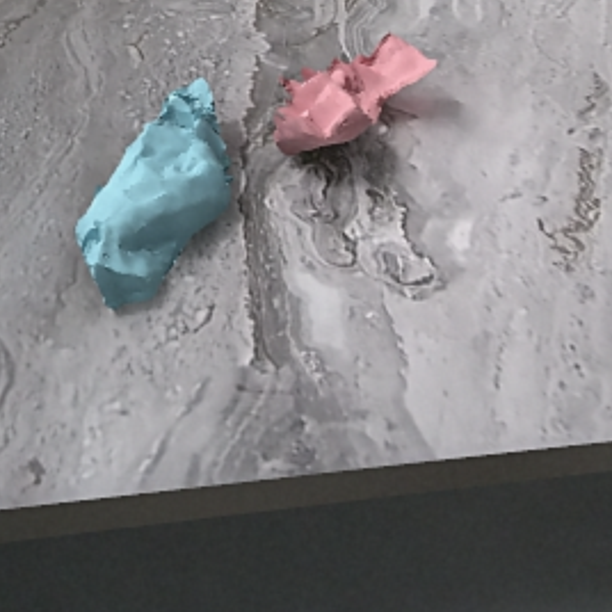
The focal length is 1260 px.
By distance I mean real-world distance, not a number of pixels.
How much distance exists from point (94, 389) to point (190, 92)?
127mm

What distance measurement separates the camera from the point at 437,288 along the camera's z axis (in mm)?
429

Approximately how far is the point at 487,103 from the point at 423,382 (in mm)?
151

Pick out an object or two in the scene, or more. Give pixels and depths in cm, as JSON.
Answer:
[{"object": "pink paper scrap", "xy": [329, 99], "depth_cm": 46.3}, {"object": "light blue paper scrap", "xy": [156, 183], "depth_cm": 42.3}]

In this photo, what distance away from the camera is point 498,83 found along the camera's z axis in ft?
1.681

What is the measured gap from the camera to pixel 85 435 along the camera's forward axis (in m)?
0.378

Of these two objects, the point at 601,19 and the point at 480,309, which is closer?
the point at 480,309

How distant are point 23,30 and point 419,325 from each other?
0.694ft

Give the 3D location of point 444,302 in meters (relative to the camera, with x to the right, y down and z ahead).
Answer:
(0.047, -0.001, 0.425)

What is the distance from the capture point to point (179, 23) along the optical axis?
20.55 inches

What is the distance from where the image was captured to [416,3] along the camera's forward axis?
54.8 centimetres

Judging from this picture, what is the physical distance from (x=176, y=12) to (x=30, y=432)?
220mm

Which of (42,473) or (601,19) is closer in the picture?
(42,473)

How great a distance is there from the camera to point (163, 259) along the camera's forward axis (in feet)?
1.384

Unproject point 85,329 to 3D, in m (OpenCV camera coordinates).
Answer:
(-0.069, 0.007, 0.405)

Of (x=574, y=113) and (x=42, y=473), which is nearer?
(x=42, y=473)

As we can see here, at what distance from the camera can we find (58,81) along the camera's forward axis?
49.0 cm

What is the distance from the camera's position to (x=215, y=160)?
1.457 ft
